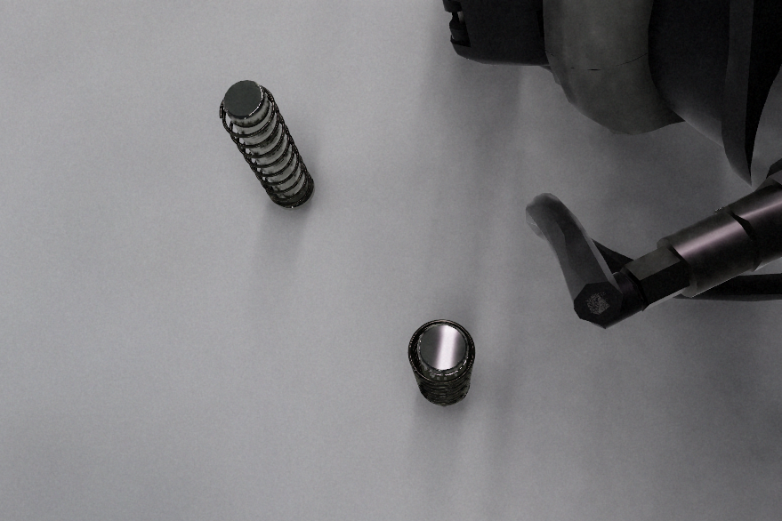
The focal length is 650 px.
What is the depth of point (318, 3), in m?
0.244
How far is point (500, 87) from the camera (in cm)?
22.4
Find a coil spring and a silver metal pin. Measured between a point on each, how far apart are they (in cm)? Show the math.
Coil spring: at (256, 132), depth ~ 17.8 cm
Silver metal pin: at (248, 116), depth ~ 17.4 cm
Gap across the image ~ 0.4 cm
Depth gap = 17.8 - 17.4 = 0.4 cm
Total distance = sqrt(gap across the image**2 + depth gap**2) = sqrt(0.4**2 + 0.4**2) = 0.6 cm
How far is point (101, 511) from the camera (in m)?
0.220
